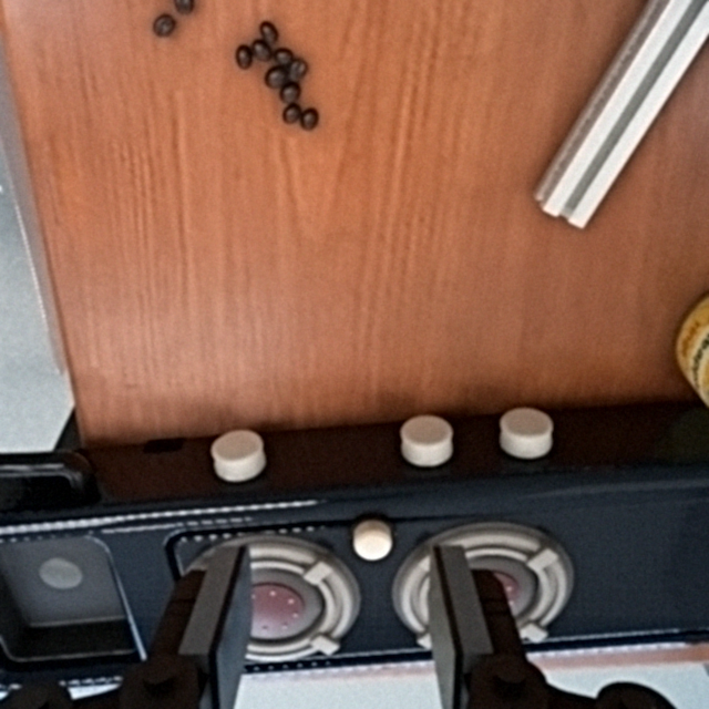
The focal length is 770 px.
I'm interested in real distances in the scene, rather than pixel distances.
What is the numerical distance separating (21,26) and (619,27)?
245 mm

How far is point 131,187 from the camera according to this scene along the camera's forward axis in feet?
1.139

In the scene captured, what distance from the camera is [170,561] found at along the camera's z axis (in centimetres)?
38.8

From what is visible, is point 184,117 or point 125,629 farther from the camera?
point 125,629

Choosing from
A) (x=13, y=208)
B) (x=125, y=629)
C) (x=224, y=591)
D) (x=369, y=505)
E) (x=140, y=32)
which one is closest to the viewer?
(x=224, y=591)

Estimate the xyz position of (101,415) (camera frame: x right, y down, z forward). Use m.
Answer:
(-0.135, 0.033, 0.411)

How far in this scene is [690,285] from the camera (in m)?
0.382

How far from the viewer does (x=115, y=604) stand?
452 mm

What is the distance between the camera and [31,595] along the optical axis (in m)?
0.446

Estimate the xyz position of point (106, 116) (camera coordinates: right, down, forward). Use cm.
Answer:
(-10.7, -10.2, 33.1)

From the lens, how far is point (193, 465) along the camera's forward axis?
0.394m

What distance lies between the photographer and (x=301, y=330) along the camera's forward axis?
1.274 ft

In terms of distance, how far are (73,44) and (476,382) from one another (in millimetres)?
247

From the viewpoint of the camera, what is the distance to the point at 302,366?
39.9 cm

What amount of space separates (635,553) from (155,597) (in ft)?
0.814

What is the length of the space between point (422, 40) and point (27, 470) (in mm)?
270

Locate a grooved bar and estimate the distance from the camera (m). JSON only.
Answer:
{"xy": [664, 62], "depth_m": 0.310}

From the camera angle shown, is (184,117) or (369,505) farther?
(369,505)
